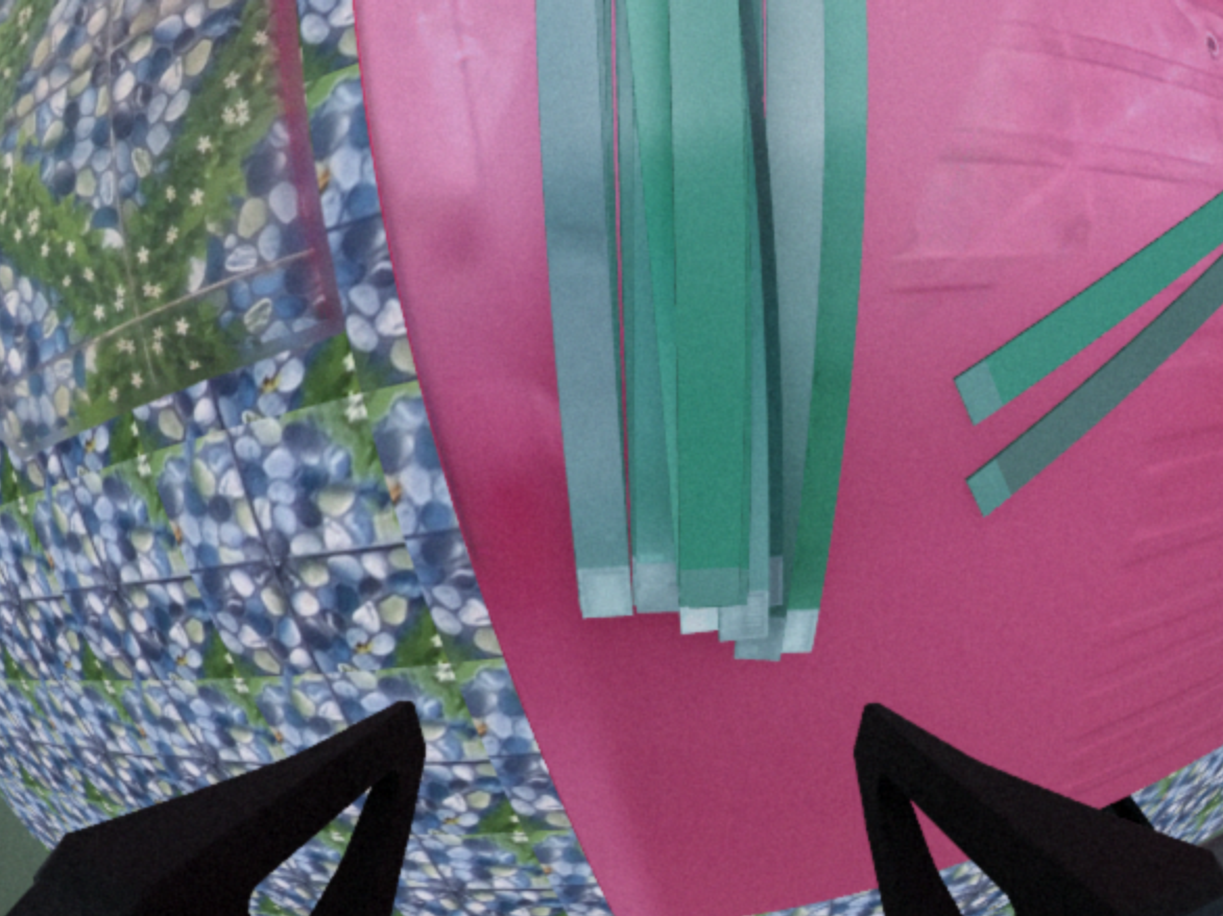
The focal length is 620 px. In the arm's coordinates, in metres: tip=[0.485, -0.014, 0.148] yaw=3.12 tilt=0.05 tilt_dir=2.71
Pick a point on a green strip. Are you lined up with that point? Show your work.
Green strip: pixel (693, 94)
Where the gripper would land: (631, 547)
Gap right in the picture ≈ 0.017 m
Gap up in the picture ≈ 0.130 m
Picture right, in the arm's axes = (cos(yaw), sin(yaw)) = (cos(3.12), sin(3.12)) = (-1.000, 0.022)
Picture up, in the arm's axes = (-sin(yaw), cos(yaw)) = (-0.022, -1.000)
Move = gap right × picture right + gap up × picture up = 0.017 × (-1.000, 0.022) + 0.130 × (-0.022, -1.000) = (-0.020, -0.130) m
Target = tip + move = (0.485, -0.014) + (-0.020, -0.130) = (0.465, -0.144) m
Length of the move = √((-0.020)² + (-0.130)²) = 0.132 m
Lined up (within 0.02 m)? 0.132 ≥ 0.02, so no
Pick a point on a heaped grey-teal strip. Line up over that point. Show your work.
Heaped grey-teal strip: pixel (577, 222)
Where the gripper would land: (631, 547)
Gap right in the picture ≈ -0.013 m
Gap up in the picture ≈ 0.097 m
Picture right, in the arm's axes = (cos(yaw), sin(yaw)) = (cos(3.12), sin(3.12)) = (-1.000, 0.022)
Picture up, in the arm's axes = (-sin(yaw), cos(yaw)) = (-0.022, -1.000)
Move = gap right × picture right + gap up × picture up = -0.013 × (-1.000, 0.022) + 0.097 × (-0.022, -1.000) = (0.011, -0.097) m
Target = tip + move = (0.485, -0.014) + (0.011, -0.097) = (0.496, -0.111) m
Length of the move = √(0.011² + (-0.097)²) = 0.098 m
Lined up to begin with (within 0.02 m)? 0.098 ≥ 0.02, so no
